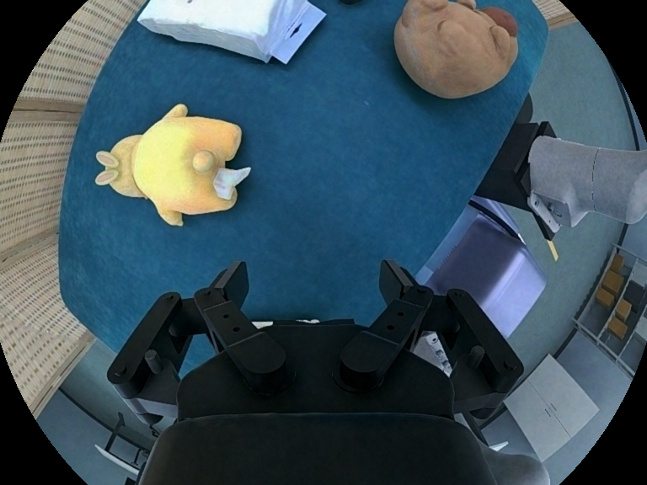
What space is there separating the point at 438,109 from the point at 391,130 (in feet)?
0.29

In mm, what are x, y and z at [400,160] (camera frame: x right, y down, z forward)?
(109, -116, 304)

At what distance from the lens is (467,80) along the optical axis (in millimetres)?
184

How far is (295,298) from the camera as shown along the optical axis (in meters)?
0.37

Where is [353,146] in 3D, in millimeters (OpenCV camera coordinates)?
(40, -130, 295)

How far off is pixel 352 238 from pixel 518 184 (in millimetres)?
336

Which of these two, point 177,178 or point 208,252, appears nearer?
point 177,178

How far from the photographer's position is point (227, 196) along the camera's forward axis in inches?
9.99

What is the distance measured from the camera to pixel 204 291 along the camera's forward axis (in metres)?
0.10

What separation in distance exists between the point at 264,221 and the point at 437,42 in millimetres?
317

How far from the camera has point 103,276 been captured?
1.090ft

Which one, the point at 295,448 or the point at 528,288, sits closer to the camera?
the point at 295,448

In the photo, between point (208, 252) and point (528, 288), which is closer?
point (208, 252)

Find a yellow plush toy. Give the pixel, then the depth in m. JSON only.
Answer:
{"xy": [165, 175], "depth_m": 0.201}

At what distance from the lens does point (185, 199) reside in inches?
9.06

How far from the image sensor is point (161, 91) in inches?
9.52

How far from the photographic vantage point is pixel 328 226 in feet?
1.08

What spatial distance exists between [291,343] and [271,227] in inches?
10.51

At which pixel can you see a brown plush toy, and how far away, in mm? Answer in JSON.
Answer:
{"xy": [426, 31], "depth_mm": 159}
